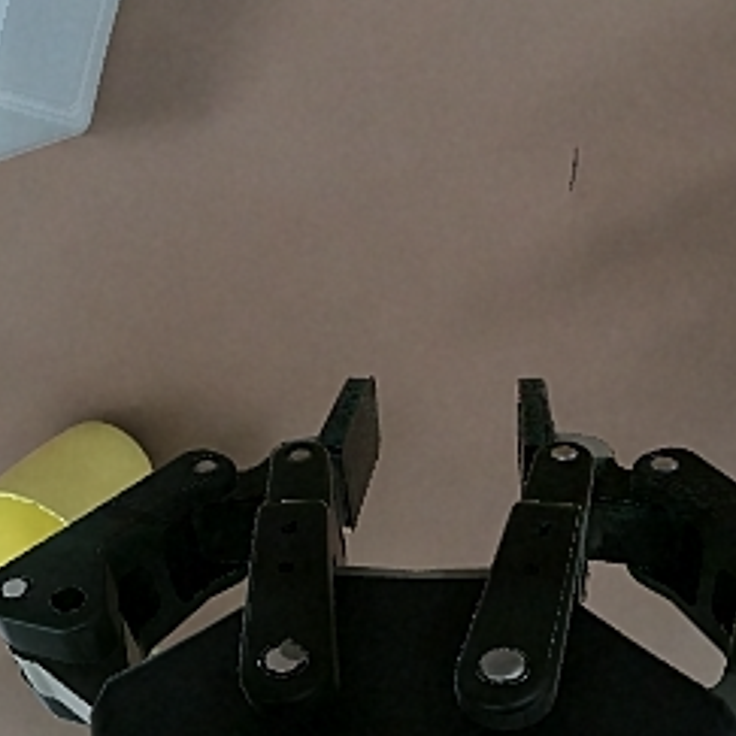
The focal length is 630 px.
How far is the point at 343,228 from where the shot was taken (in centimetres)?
26.6

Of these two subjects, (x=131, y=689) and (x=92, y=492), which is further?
(x=92, y=492)

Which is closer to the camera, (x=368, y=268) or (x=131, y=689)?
(x=131, y=689)

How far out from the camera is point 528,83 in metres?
0.24

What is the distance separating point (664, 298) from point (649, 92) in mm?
97

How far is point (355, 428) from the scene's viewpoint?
0.480 ft

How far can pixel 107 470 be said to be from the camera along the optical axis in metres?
0.27

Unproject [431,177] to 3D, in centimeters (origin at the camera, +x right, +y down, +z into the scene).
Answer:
(2.6, -7.9, 25.5)

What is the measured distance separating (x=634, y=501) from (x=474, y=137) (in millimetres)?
184

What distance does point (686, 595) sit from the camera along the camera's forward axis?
0.10m

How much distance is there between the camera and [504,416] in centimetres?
29.8

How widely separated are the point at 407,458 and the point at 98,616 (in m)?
0.23

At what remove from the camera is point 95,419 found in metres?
0.31

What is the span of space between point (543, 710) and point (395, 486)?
0.820ft

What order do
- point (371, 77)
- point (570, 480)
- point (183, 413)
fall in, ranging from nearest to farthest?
point (570, 480)
point (371, 77)
point (183, 413)

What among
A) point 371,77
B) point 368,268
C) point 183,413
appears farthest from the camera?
point 183,413

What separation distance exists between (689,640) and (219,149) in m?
0.40

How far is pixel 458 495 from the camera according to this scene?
1.039ft

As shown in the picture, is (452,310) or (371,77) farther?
(452,310)

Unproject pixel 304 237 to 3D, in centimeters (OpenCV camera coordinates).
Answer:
(-2.8, -5.5, 26.8)

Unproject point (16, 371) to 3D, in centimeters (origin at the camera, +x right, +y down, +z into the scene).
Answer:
(-18.6, 1.2, 30.5)

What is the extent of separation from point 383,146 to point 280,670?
220mm

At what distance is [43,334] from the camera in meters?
0.30
